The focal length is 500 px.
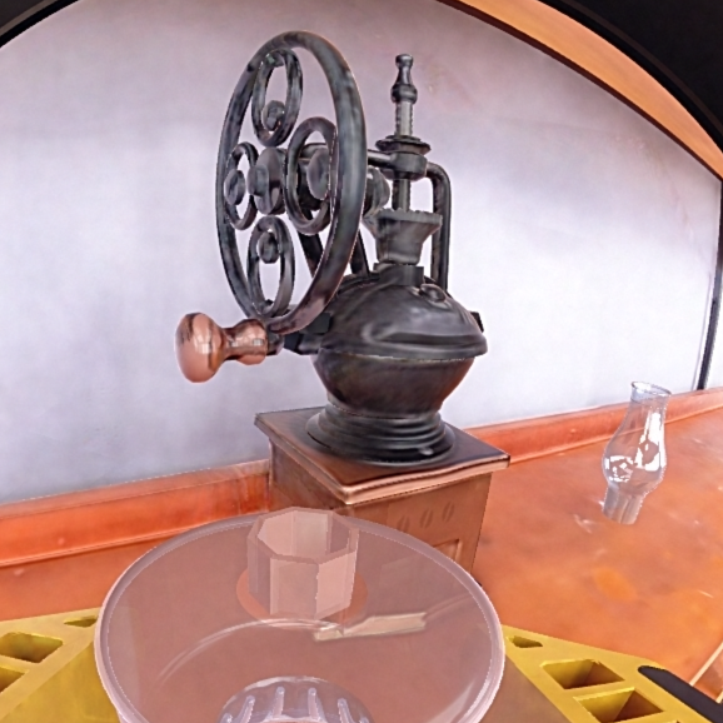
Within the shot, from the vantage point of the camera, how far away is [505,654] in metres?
0.070

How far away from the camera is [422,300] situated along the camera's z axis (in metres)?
0.191

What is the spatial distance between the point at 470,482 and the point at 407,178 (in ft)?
0.438

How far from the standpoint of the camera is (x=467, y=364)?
200mm

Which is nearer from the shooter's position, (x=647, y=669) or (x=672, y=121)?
(x=647, y=669)

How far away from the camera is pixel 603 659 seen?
66 millimetres

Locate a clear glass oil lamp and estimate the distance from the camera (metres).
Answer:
[290, 646], 0.059 metres

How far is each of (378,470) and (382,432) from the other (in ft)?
0.065

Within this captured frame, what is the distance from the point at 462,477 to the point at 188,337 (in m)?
0.124

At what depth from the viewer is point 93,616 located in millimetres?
72

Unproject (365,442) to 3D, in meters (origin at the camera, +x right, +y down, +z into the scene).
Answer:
(0.002, 0.033, 0.203)

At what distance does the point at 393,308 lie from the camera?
0.608 feet

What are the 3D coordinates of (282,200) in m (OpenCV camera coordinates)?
(-0.026, -0.056, 0.165)

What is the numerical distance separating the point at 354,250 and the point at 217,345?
68 millimetres

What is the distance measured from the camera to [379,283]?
8.01 inches

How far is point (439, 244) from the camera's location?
0.720 ft

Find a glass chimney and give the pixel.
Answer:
(644, 449)

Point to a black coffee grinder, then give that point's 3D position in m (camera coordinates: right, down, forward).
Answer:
[389, 392], at (0.011, 0.012, 0.192)

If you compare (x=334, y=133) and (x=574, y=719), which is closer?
(x=574, y=719)

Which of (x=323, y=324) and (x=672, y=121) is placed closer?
(x=323, y=324)
